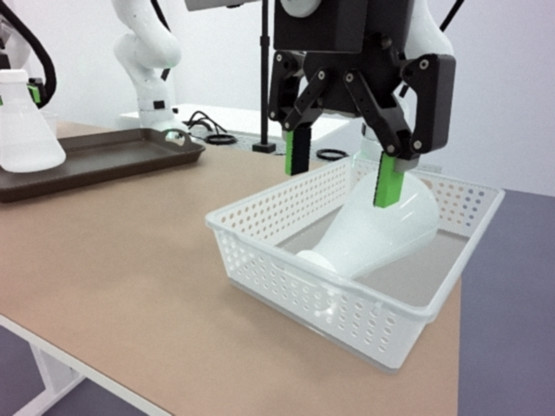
pixel <307, 40> camera range (centimetres):
21.0
camera-to-pixel <323, 22> distance (centimetres):
19.8
depth of pixel <466, 285> (centimetres):
179.4
the white basket located at <407, 289> range from camera (centimetres):
34.8
depth reading for pixel <148, 343> (centimetres):
27.9
distance from camera to pixel <58, 5> (centimetres):
159.9
